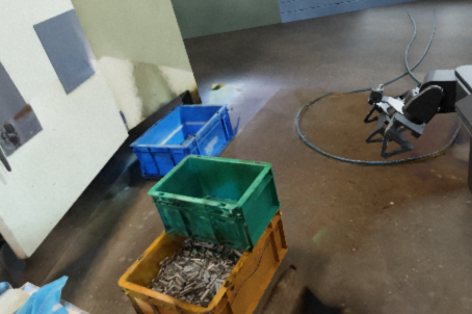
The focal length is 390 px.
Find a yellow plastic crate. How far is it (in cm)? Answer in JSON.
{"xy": [165, 242], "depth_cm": 115.1}
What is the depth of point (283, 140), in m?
1.865
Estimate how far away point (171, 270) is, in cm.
110.1
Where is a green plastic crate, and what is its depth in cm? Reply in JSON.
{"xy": [210, 205], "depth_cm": 98.5}
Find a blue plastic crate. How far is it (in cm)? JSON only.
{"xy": [159, 159], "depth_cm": 173.4}
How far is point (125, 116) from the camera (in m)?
1.715
